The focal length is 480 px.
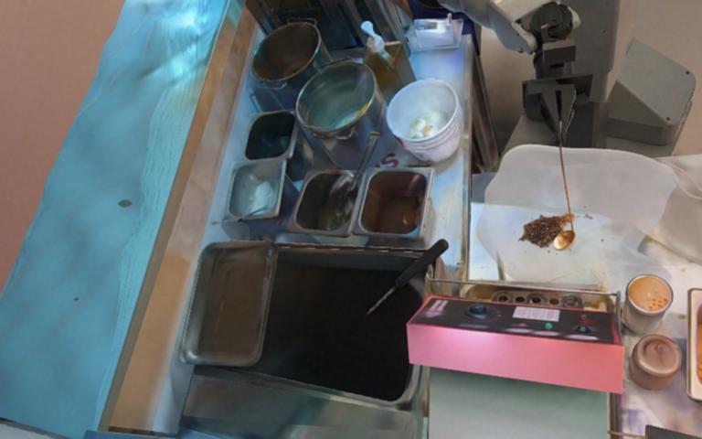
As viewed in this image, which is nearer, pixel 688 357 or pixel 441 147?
pixel 688 357

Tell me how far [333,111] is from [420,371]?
777 millimetres

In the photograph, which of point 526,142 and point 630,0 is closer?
point 630,0

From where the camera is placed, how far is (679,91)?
147.3 centimetres

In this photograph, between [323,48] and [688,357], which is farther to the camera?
[323,48]

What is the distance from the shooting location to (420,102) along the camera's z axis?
47.49 inches

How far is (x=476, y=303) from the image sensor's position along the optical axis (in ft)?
2.232

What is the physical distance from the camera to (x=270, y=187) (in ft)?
4.256

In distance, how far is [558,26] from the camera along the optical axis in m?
0.786

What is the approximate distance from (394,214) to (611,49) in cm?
62.1

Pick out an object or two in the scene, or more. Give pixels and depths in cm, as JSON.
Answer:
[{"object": "metal spoon", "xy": [564, 238], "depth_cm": 82.3}, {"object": "fryer control panel", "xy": [476, 333], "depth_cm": 59.8}, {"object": "shallow metal pan", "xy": [249, 268], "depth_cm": 109.7}, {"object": "steel sauce pan", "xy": [402, 204], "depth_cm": 115.5}]

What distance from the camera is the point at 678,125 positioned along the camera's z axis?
1.468 metres

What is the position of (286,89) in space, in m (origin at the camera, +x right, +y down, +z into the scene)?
(-0.177, -0.357, 1.318)

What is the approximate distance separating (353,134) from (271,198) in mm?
286

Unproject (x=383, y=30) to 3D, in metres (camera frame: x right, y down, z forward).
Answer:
(0.089, -0.519, 1.323)

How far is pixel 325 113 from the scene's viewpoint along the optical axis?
1336mm

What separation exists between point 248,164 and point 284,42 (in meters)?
0.420

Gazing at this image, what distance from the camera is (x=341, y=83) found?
1.287 metres
